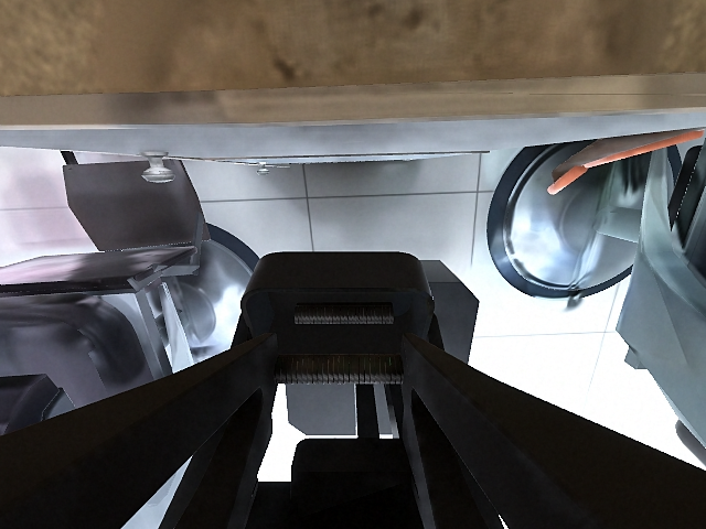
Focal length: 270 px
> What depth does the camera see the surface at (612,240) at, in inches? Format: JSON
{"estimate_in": 36.3}
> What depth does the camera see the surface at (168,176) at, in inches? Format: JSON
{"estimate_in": 8.6}
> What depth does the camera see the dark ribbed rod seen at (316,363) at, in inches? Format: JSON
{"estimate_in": 2.9}
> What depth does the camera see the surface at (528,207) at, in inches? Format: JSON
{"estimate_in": 36.4}
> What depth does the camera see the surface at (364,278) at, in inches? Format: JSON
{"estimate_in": 3.1}
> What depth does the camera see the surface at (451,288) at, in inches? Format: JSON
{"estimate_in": 31.7}
